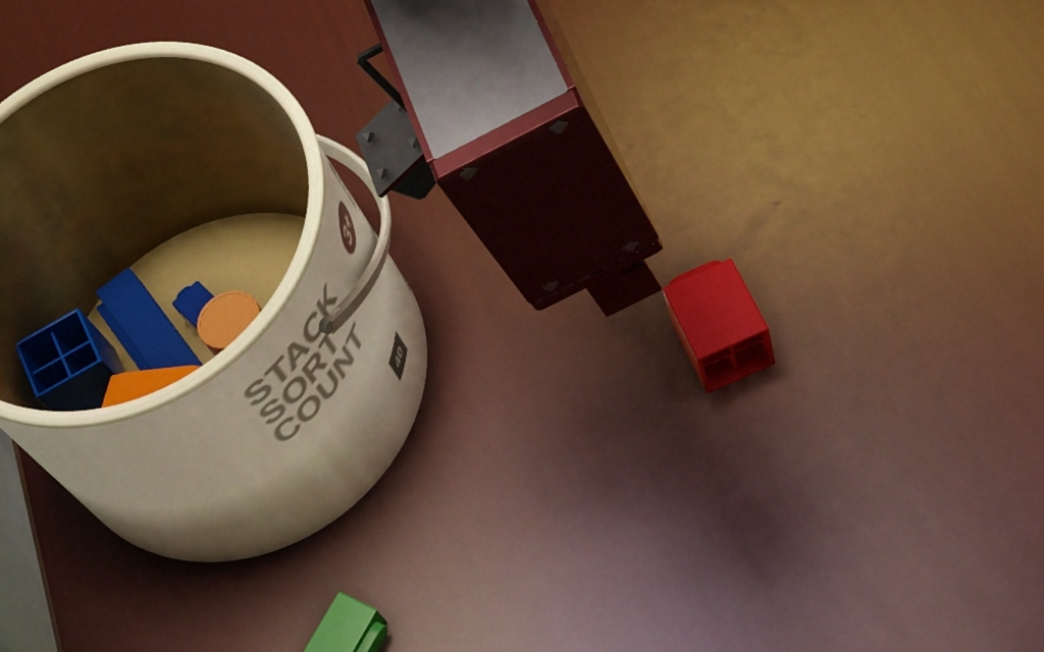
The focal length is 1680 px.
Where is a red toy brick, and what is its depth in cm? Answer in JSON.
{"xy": [711, 303], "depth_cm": 69.1}
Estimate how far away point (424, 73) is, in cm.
45.6
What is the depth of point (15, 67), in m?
0.89
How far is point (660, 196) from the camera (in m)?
0.76
